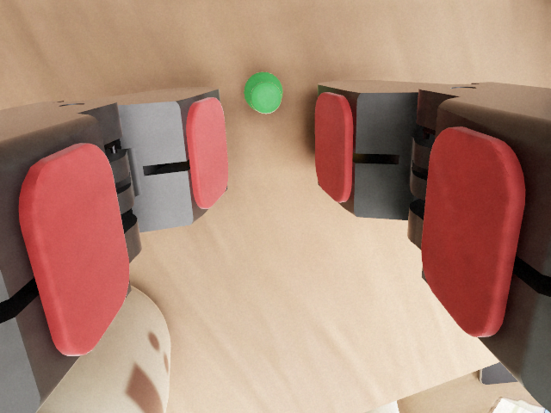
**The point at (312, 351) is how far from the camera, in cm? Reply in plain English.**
From the lens, the point at (312, 351) is about 21.8 centimetres away.

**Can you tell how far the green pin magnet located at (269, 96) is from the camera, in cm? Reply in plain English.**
From where the picture was taken, the green pin magnet located at (269, 96) is about 14.8 centimetres away.

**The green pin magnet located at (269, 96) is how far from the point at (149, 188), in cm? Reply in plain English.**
The real-world distance between the point at (149, 188) and the green pin magnet located at (269, 96) is approximately 5.6 centimetres.

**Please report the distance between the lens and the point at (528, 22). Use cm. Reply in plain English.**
The point at (528, 22) is at a depth of 16.6 centimetres.

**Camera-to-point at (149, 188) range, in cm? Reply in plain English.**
Along the camera's viewing axis, the point at (149, 188) is 12.2 centimetres out.

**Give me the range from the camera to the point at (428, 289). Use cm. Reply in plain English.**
The camera depth at the point at (428, 289) is 20.9 centimetres.

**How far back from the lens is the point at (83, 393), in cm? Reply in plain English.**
The picture puts the point at (83, 393) at a depth of 12.7 centimetres.

